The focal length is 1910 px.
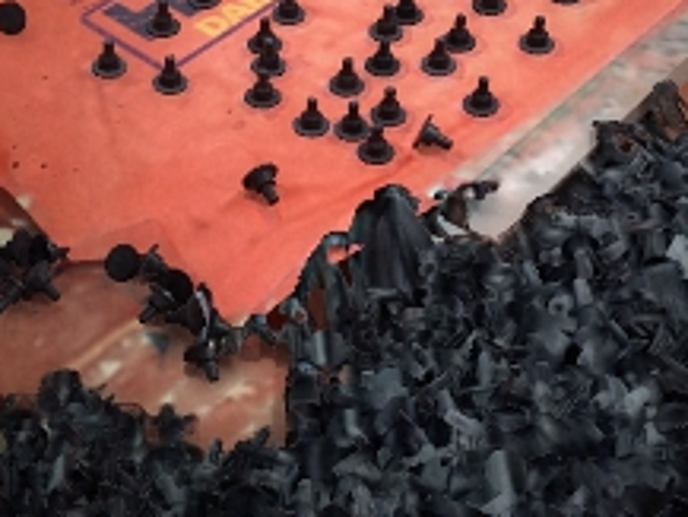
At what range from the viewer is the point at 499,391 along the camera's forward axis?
0.614 meters

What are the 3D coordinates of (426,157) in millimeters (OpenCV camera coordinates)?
(30, -37, 717)

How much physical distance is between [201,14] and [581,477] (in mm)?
290

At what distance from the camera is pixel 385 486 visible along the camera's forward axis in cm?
58.9

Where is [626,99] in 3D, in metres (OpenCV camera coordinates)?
(0.107, -0.060, 0.758)

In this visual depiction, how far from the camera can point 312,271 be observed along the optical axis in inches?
26.19

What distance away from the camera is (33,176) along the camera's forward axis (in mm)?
710

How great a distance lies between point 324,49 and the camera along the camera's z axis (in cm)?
77.0

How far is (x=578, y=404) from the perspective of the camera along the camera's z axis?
618 millimetres

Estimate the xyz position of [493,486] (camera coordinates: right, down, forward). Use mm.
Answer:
(45, 69, 580)

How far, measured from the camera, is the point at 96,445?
61.0cm

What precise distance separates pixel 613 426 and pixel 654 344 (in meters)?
0.039

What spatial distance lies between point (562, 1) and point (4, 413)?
1.008ft

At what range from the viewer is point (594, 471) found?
592 mm

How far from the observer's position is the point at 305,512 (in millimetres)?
581
